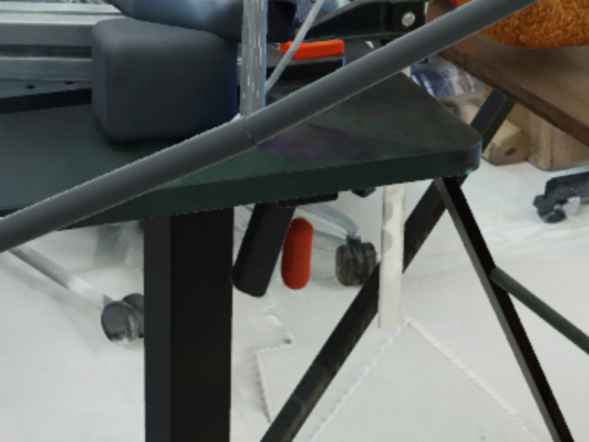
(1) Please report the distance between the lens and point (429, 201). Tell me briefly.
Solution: Estimated at 1.82m.
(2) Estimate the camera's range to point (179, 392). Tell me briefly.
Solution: About 1.33m.
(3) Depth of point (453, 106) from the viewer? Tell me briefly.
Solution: Depth: 3.13m.
